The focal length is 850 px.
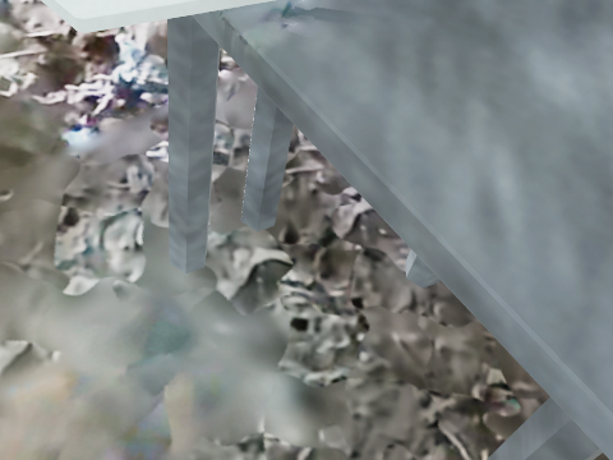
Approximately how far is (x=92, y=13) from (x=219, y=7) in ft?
0.259

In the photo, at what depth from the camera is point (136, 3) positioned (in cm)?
51.5

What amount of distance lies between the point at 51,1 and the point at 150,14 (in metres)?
0.059

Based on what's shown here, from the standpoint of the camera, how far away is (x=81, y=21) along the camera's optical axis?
0.503 metres

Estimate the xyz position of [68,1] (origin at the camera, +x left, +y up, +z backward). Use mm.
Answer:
(143, 137, -508)

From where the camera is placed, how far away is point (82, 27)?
508mm

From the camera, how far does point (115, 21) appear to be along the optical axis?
1.680ft

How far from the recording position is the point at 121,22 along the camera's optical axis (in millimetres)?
515

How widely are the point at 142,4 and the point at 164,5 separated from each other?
13 millimetres

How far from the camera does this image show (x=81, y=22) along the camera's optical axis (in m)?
0.504

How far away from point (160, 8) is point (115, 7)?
27mm

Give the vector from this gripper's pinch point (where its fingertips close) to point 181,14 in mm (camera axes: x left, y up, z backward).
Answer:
(82, 155, -428)

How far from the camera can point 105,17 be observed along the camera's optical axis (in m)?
0.507

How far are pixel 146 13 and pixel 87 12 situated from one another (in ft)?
0.115

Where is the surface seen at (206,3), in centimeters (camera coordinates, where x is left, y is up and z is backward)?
(6.3, 14.1, -52.7)

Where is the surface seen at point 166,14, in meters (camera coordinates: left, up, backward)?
(0.087, 0.133, -0.523)

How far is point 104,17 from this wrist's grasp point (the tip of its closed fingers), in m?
0.450

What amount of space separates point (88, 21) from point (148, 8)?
3.7 cm

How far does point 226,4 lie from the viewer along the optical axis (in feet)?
1.755

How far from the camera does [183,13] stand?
527 mm
